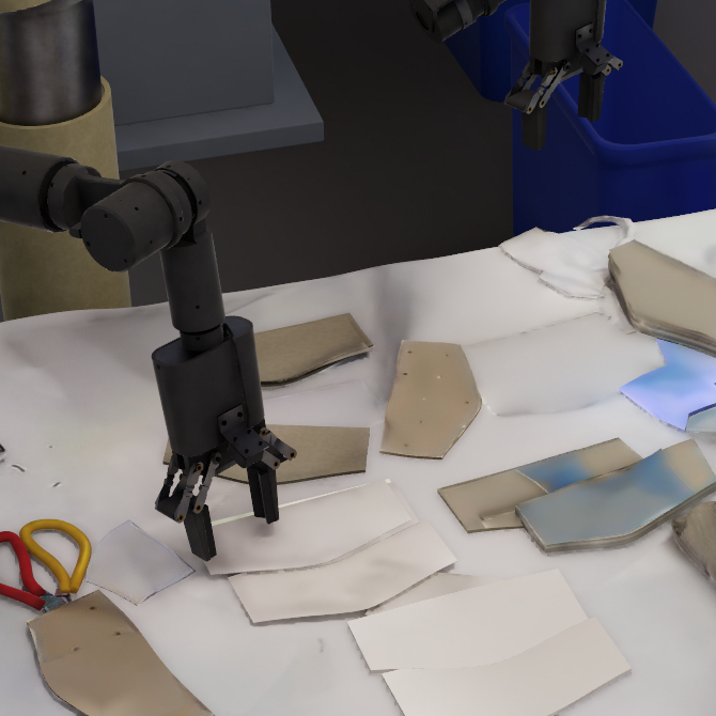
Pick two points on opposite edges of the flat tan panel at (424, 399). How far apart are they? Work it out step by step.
True span ≈ 9.3 cm
Endpoints: (390, 394), (480, 408)
Apparent span = √((480 − 390)² + (408 − 394)²) = 91 px
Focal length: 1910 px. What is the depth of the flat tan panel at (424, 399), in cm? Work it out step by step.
Distance = focal length × true span / apparent span = 1910 × 9.3 / 91 = 195.2 cm
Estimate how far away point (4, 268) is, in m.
2.25
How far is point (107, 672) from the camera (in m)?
1.64
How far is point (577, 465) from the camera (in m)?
1.83
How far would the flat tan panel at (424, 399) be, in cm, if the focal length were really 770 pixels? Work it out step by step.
Distance = focal length × true span / apparent span = 770 × 9.3 / 91 = 78.7 cm
